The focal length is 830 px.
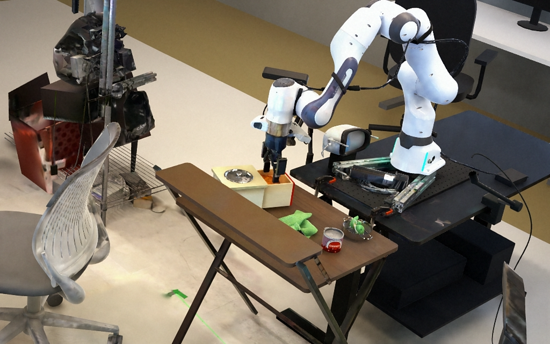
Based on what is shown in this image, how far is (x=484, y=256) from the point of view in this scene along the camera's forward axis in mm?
3570

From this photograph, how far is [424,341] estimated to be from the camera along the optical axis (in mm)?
3464

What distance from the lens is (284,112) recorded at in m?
2.677

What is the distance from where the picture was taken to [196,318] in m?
3.400

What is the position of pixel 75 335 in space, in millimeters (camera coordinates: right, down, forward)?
(-770, 631, 3203)

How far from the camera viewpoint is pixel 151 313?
3.389 m

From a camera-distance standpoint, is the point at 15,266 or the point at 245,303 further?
the point at 245,303

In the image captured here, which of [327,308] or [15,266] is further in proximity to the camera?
[15,266]

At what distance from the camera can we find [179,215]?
162.53 inches

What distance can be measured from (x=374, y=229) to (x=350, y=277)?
12.80 inches

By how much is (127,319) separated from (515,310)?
165.3cm

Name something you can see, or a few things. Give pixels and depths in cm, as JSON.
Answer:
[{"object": "grey mesh chair", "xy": [32, 265], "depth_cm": 275.1}, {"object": "purple container", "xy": [330, 246], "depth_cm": 262.2}]

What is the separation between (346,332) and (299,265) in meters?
0.505

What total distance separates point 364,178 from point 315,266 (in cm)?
58.2

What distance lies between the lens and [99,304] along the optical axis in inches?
133.74

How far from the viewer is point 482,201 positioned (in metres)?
3.057

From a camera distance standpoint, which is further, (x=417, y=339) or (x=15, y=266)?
(x=417, y=339)

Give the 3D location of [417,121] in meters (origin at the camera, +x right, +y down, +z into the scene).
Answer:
(0.513, -0.183, 2.984)
